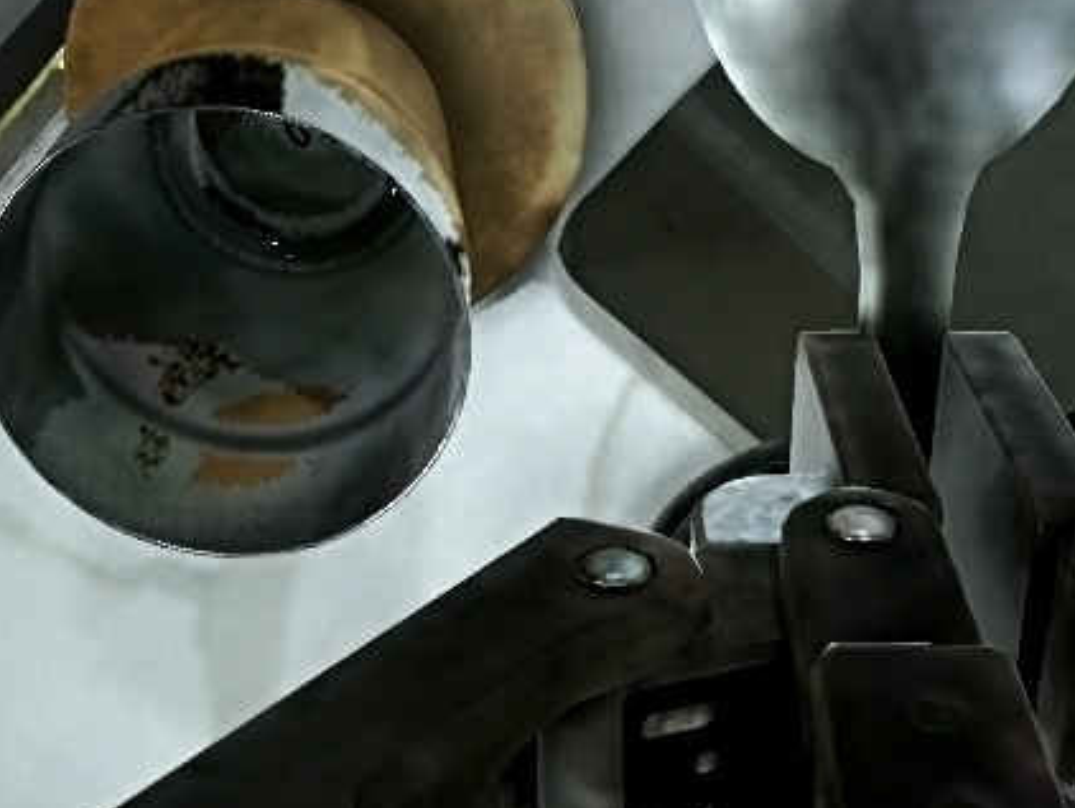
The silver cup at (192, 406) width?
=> about 80 mm
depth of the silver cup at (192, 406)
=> about 287 mm
